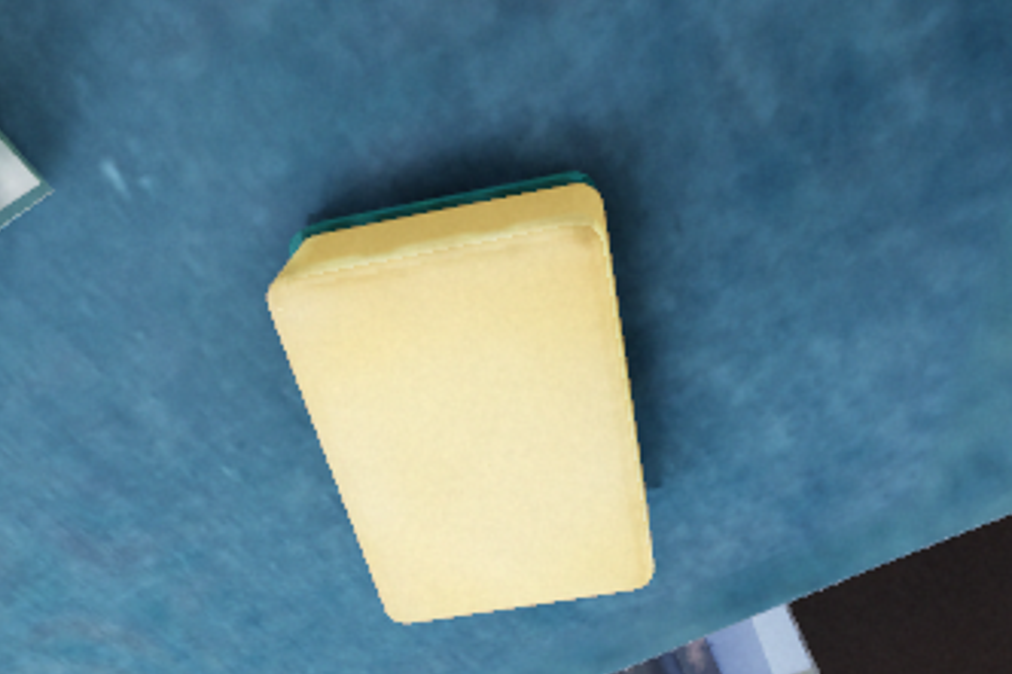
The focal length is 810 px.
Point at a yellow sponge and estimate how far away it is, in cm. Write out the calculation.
Position in the image: (449, 410)
Opposite edges: (314, 423), (627, 376)
Span in the image = sqrt((627 - 314)**2 + (423 - 376)**2) = 317 px
True span ~ 7.2 cm
Depth = focal length * true span / span in the image = 810 * 7.2 / 317 = 18.4 cm
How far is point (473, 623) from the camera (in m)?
0.269
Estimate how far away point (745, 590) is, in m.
0.264
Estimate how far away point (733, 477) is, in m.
0.241
